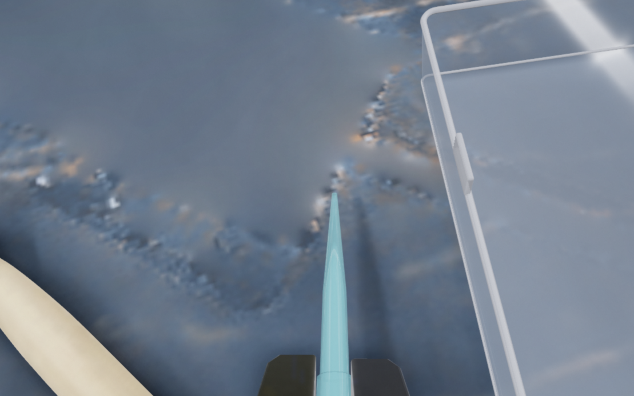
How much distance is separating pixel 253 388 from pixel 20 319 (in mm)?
61

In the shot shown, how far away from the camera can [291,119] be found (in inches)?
7.16

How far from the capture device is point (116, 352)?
0.466ft

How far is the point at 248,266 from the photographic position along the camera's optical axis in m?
0.154

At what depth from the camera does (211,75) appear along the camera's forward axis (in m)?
0.194

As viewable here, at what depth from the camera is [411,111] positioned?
0.599ft

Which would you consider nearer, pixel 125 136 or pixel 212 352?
pixel 212 352

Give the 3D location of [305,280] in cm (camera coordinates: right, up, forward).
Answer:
(-0.3, -2.4, 15.1)

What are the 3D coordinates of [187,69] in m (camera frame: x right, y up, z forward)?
(-0.048, 0.048, 0.195)

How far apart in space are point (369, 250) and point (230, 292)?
0.141ft

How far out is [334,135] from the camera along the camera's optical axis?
0.178 meters

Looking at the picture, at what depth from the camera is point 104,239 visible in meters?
0.160

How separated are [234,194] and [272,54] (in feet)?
0.207

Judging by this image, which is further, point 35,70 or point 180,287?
point 35,70

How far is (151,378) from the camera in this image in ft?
0.453

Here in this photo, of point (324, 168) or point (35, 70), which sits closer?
point (324, 168)

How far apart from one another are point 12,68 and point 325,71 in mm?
118

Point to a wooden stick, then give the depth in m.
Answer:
(27, 306), 0.133 m
